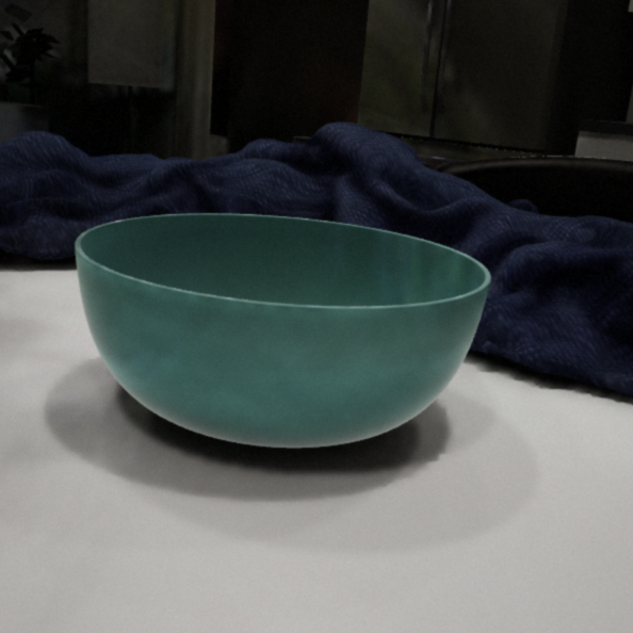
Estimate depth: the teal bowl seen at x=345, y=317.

about 250 mm

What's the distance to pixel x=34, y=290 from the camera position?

about 486 mm

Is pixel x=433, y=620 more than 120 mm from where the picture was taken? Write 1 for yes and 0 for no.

1

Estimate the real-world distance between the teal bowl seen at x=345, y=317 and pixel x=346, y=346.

about 11 mm

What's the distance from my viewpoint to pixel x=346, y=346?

about 254 mm

